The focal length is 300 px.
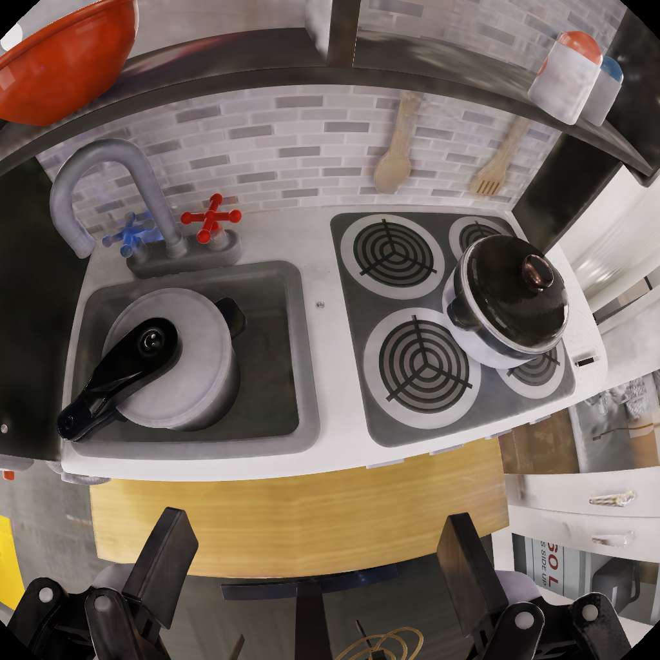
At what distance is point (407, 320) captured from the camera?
0.284m

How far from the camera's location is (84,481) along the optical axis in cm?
25.2

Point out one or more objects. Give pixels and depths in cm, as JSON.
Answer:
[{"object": "white shaker", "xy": [564, 89], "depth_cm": 9.1}, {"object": "black lid", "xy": [538, 300], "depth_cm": 21.3}, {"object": "faucet", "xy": [138, 156], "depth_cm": 16.5}, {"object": "blue cross tap handle", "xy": [129, 229], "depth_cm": 23.5}, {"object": "wooden spoon", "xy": [391, 178], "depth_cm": 29.8}, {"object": "orange bowl", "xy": [108, 71], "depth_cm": 8.1}]

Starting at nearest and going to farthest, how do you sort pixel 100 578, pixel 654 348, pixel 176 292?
pixel 100 578 < pixel 176 292 < pixel 654 348

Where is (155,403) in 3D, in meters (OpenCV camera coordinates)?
(-0.142, 0.060, 0.213)

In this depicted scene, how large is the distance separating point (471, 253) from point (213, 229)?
235 mm

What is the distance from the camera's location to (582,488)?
500 millimetres

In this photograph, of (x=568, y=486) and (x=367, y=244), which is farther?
(x=568, y=486)

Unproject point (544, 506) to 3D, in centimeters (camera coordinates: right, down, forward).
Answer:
(64.0, 52.7, 63.2)

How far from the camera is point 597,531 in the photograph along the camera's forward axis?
0.414 meters

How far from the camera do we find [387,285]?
0.298m

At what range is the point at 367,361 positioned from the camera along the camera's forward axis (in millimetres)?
265

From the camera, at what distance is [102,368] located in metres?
0.200

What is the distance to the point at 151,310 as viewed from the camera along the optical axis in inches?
9.63

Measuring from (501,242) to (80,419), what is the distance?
1.330ft

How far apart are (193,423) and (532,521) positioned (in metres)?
1.027

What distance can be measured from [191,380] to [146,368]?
1.50 inches

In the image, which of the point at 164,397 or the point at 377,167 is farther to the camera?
the point at 377,167
